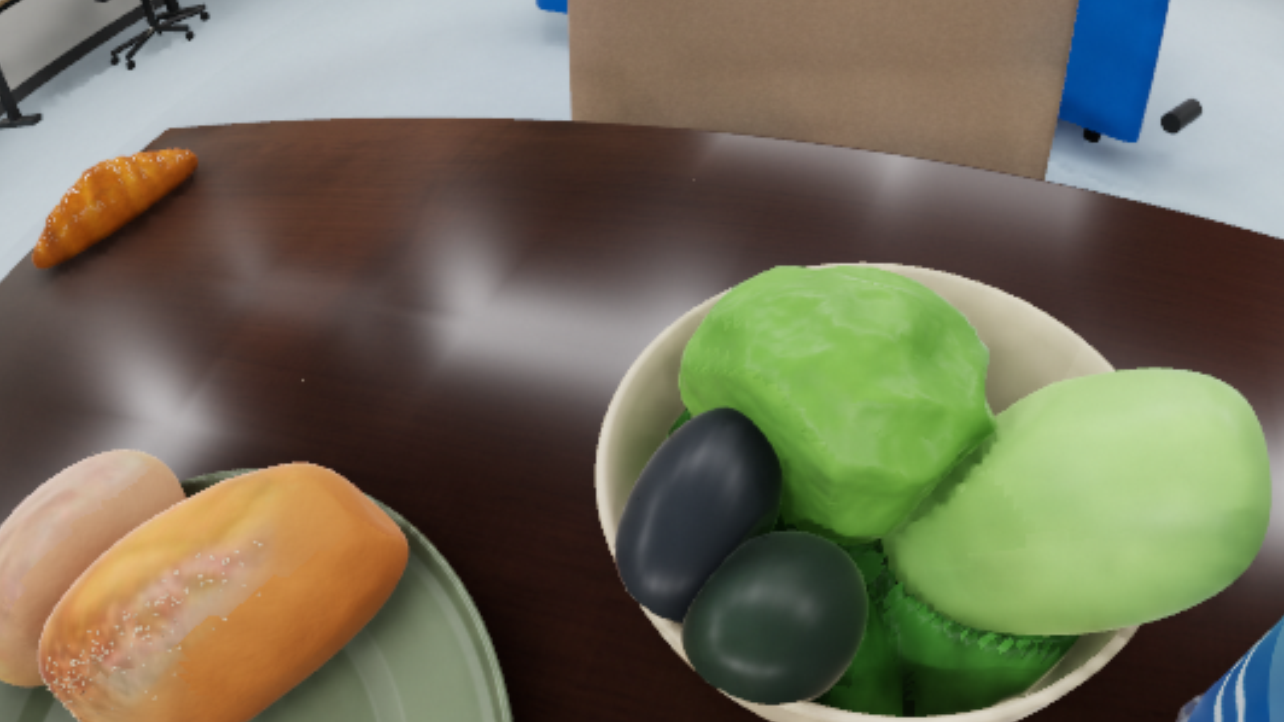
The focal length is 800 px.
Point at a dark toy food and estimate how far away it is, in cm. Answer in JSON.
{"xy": [792, 602], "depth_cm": 17.5}
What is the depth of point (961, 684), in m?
0.21
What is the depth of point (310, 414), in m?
0.33
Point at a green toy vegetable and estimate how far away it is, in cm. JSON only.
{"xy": [858, 377], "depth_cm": 19.8}
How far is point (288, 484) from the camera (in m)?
0.22
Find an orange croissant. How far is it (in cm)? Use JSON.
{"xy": [117, 191], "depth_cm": 43.6}
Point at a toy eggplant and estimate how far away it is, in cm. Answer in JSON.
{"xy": [708, 484], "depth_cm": 19.7}
